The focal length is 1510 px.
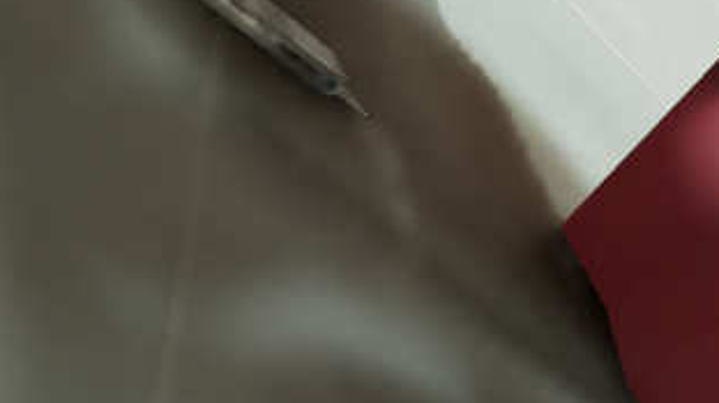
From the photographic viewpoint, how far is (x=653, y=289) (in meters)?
0.554

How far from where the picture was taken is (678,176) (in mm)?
556

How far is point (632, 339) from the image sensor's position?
0.551 metres

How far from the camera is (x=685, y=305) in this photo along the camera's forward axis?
53.4 centimetres

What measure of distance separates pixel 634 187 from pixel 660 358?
7.1 centimetres

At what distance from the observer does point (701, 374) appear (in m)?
0.519

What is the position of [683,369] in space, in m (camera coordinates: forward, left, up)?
(0.525, -0.114, -0.059)

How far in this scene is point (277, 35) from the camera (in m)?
0.464

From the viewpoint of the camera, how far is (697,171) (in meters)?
0.551

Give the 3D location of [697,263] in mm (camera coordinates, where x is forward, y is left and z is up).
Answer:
(539, -122, -23)

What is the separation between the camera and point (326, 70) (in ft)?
1.566

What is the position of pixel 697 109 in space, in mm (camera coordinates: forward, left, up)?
(552, -125, 34)

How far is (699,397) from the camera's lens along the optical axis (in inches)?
20.45
